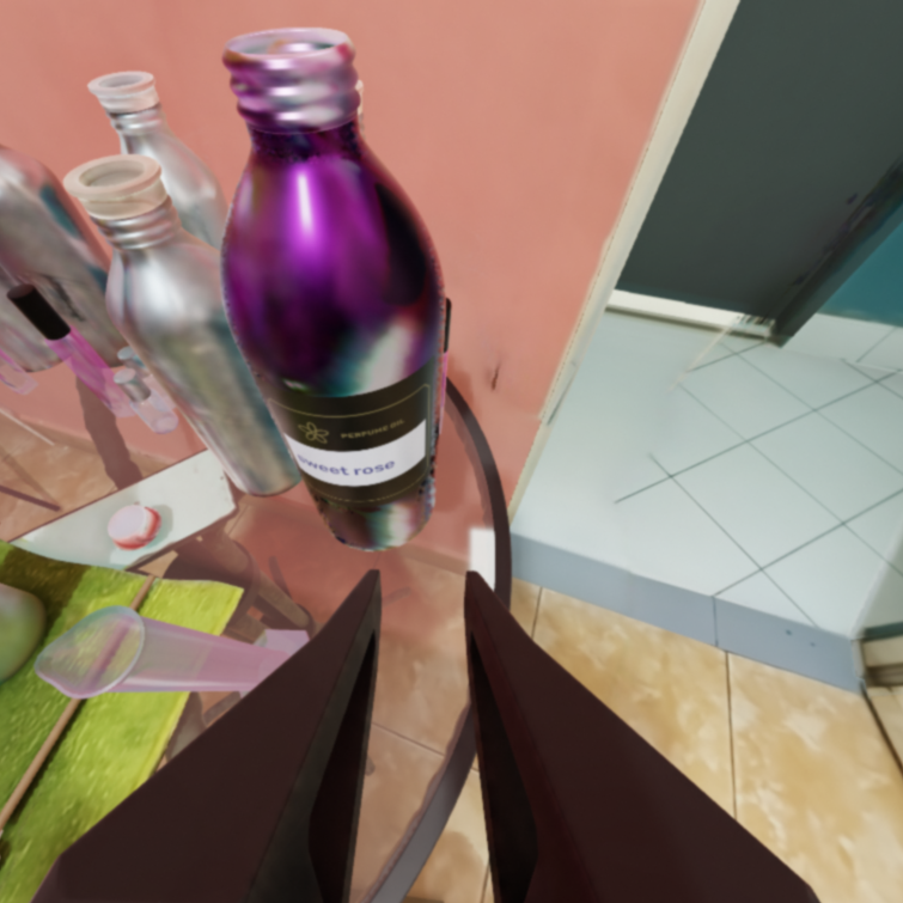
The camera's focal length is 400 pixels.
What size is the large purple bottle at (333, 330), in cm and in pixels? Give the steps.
Actual span ~ 22.8 cm
Endpoints: (333, 30), (333, 535)
Apparent span = 535 - 30 = 505 px
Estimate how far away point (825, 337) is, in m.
1.378
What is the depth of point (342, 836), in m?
0.074
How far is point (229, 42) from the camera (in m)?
0.105
